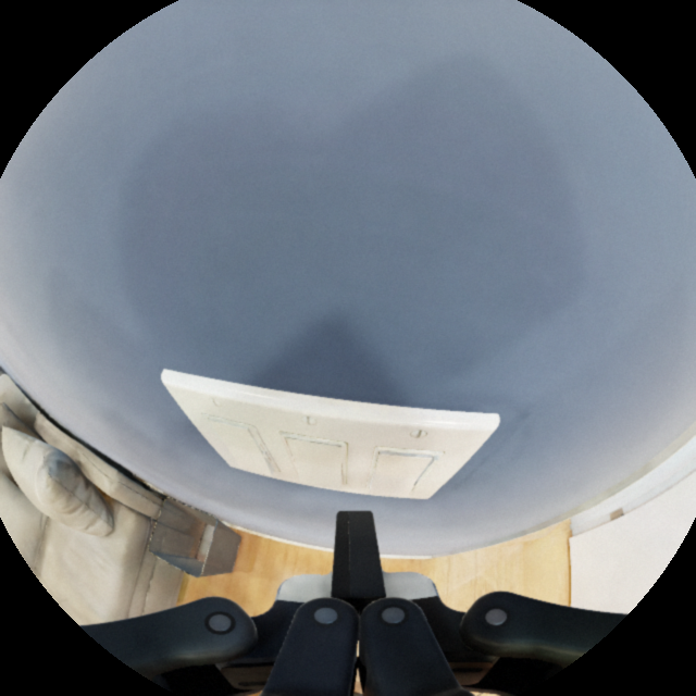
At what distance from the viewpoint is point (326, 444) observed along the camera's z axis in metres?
0.119

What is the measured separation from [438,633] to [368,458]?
0.330 feet

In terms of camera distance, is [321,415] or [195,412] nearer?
[321,415]

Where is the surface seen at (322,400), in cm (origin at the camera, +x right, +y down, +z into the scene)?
(-1.0, 2.1, 10.5)

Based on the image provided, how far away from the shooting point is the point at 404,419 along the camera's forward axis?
10.0 cm

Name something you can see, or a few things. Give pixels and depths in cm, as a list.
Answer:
- wall light switch [413,429]: 10.1 cm
- trash bin [177,521]: 80.2 cm
- sofa pillow [96,505]: 51.9 cm
- light switch rocker [250,456]: 14.9 cm

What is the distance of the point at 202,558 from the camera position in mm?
847

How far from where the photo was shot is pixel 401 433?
10.5cm

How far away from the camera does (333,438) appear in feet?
0.382

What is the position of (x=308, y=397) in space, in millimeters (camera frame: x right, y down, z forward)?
(-16, 20, 106)

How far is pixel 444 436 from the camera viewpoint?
10.3cm

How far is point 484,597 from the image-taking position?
30 millimetres

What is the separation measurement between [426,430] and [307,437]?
5.5cm

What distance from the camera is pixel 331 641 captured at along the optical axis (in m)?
0.024

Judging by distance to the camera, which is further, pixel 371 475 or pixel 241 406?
pixel 371 475

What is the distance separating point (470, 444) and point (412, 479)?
0.047m

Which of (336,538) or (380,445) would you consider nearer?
(336,538)

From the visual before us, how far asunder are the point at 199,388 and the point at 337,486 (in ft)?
0.340
